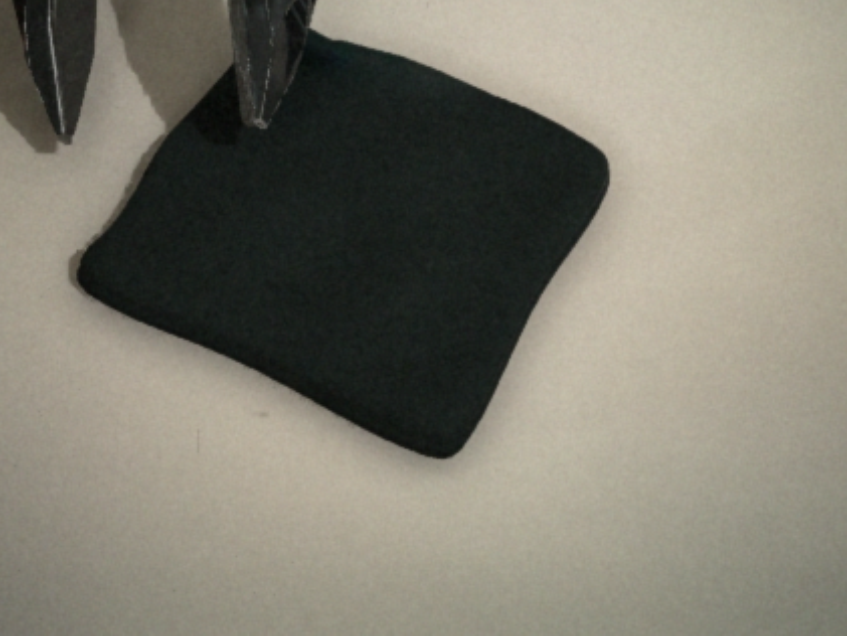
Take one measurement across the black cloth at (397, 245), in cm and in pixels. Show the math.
True size ≈ 10.5 cm
Endpoints: (167, 135), (532, 310)
Apparent size = √((532 − 167)² + (310 − 135)²) = 405 px
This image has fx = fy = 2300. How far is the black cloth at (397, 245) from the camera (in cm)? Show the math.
Distance from the camera = focal length × true size / apparent size = 2300 × 10.5 / 405 = 59.6 cm
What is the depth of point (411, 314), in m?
0.56
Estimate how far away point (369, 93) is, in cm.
61.2
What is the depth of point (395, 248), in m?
0.57
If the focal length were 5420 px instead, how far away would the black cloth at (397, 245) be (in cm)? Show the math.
Distance from the camera = focal length × true size / apparent size = 5420 × 10.5 / 405 = 140.5 cm
